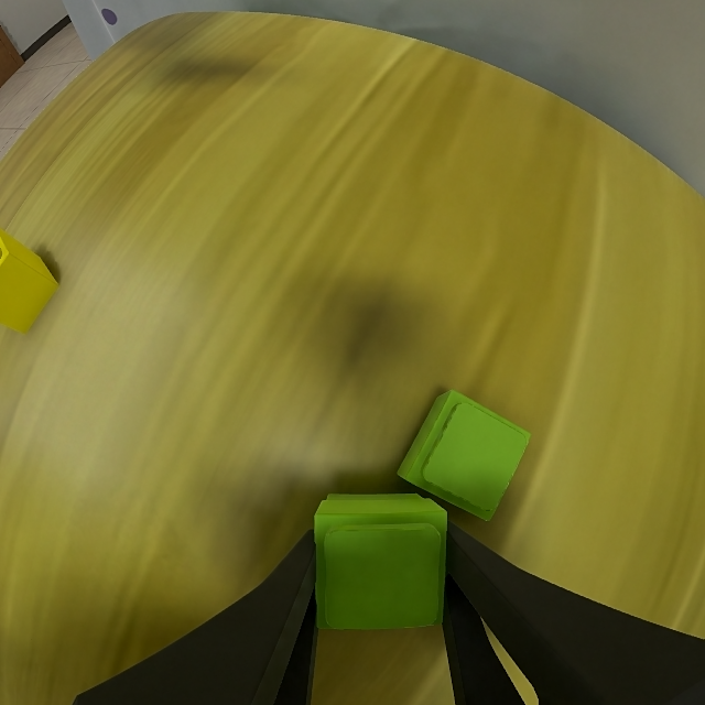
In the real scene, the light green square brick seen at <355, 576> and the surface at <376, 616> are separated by 1.2 cm, point to point.
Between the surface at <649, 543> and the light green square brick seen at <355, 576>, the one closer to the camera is the light green square brick seen at <355, 576>.
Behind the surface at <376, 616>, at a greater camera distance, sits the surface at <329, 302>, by 6.8 cm.
